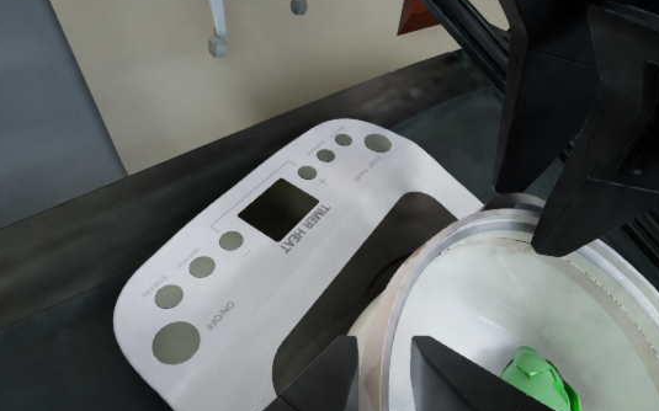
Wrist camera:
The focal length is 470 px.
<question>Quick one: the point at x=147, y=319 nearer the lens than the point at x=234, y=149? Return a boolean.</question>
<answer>True</answer>
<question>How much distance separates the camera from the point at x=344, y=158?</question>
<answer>8.3 in.</answer>
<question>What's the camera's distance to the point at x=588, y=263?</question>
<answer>5.9 in.</answer>
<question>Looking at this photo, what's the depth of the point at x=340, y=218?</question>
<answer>7.4 in.</answer>
